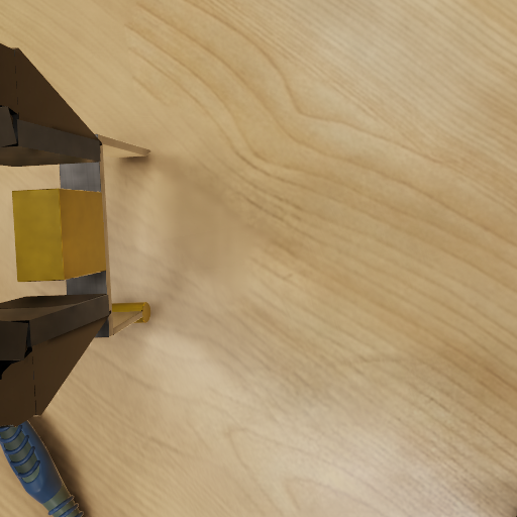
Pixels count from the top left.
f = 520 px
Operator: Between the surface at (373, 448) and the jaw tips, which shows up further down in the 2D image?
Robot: The surface at (373, 448).
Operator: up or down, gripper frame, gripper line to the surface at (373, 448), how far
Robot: 83 millimetres down.
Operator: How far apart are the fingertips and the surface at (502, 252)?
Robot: Approximately 152 millimetres.
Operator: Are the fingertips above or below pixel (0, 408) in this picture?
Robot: Above.
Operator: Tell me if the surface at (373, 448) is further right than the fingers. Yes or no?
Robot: Yes.
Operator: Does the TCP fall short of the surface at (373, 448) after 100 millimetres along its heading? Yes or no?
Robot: No.
